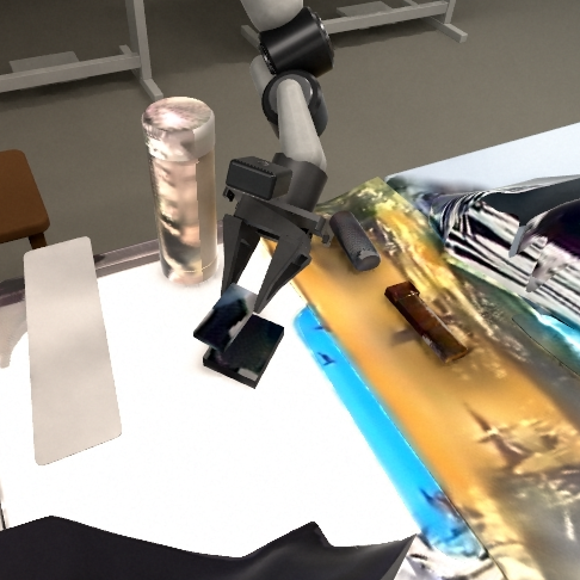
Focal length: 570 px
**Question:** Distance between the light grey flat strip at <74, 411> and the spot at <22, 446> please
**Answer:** 5.3 cm.

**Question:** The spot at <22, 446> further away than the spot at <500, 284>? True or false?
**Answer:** False.

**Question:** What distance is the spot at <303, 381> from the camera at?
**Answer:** 56.1 cm.

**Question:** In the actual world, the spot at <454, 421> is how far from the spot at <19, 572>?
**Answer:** 39.5 cm.

